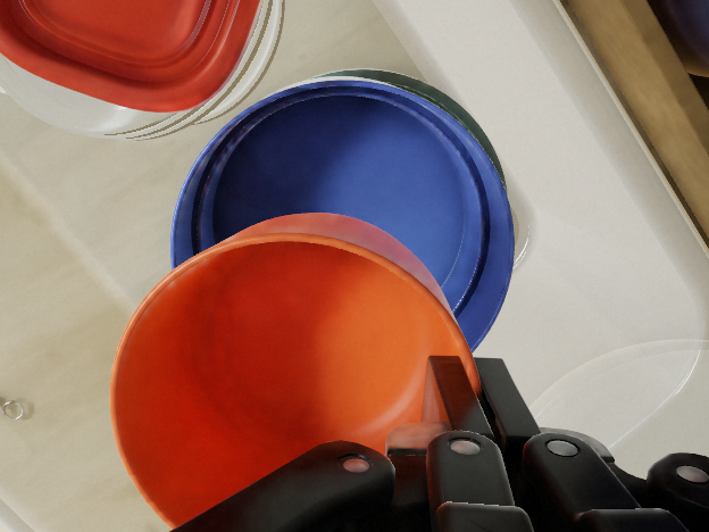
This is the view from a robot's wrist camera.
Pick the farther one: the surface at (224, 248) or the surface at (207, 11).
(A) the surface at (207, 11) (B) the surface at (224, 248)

(A)

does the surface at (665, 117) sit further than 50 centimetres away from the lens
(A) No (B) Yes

(A)

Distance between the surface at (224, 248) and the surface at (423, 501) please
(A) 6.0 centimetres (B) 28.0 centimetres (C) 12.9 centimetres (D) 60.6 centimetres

(A)

